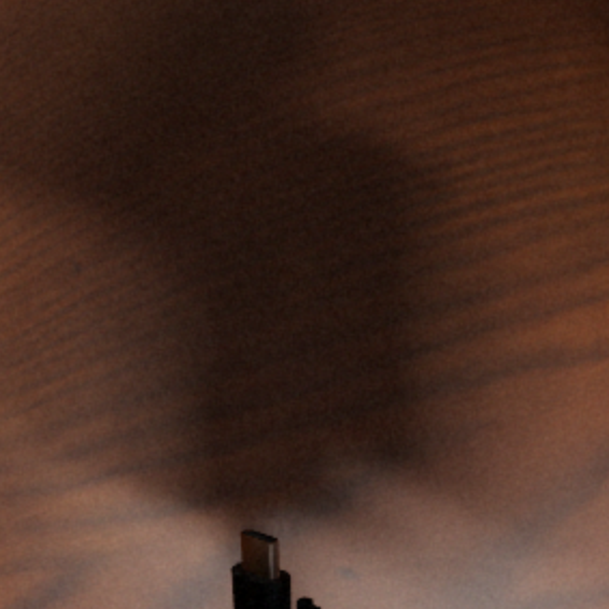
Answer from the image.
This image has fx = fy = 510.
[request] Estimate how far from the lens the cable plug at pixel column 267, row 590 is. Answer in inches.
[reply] 2.9 inches.
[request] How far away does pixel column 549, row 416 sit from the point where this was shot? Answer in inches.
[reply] 4.5 inches.
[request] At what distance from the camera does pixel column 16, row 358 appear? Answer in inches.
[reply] 4.8 inches.
